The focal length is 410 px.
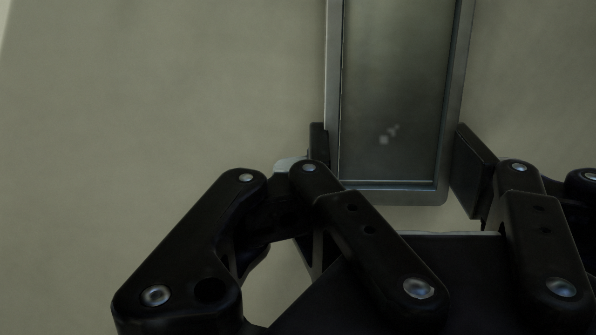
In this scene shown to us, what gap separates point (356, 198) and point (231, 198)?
3.3 cm

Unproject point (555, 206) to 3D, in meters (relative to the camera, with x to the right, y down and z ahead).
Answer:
(0.060, 0.009, 0.096)

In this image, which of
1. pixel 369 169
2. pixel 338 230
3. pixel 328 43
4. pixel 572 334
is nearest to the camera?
pixel 572 334

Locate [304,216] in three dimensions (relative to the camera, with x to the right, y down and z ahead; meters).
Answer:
(0.002, 0.015, 0.126)

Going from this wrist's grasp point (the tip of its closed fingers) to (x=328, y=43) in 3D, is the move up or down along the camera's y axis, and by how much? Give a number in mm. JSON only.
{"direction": "up", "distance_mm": 33}

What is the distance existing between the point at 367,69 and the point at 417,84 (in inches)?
0.76

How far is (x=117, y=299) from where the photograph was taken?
3.07 inches

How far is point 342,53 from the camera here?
149 millimetres

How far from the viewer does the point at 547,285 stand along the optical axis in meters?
0.073

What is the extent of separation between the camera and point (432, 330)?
71mm

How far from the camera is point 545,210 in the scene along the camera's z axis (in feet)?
0.311

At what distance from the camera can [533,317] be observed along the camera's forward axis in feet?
0.238

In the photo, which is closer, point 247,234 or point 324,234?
point 324,234

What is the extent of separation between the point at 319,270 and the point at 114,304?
2.00 inches

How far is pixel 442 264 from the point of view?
0.089 m

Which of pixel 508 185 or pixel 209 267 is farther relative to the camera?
pixel 508 185

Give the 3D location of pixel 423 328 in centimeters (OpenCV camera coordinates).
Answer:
(2.1, 2.7, 7.1)

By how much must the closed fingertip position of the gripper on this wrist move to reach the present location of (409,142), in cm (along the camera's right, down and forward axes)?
(0.9, 0.1, -1.1)

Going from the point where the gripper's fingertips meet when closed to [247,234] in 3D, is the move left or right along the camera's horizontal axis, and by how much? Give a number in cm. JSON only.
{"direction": "left", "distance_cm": 4.9}

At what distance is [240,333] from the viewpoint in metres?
0.081

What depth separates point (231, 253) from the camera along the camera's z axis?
0.343 feet

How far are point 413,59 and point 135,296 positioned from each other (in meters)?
0.119

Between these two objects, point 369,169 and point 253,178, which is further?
point 369,169

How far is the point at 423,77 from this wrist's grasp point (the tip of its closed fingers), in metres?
0.032

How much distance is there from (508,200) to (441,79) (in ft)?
0.213

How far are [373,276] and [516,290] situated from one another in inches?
1.08

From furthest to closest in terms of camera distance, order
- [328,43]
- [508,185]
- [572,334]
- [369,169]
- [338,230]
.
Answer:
[369,169] > [328,43] > [508,185] > [338,230] > [572,334]
